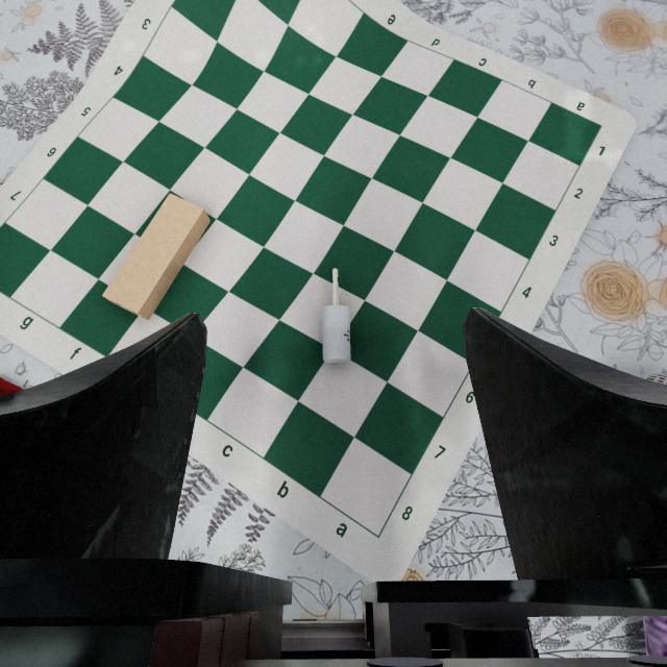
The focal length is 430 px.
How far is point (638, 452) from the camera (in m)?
0.068
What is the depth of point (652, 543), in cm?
6.5
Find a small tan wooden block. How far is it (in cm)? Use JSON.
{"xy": [161, 265], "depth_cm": 25.5}
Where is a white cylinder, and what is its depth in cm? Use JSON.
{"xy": [337, 328], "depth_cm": 24.2}
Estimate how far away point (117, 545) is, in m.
0.093
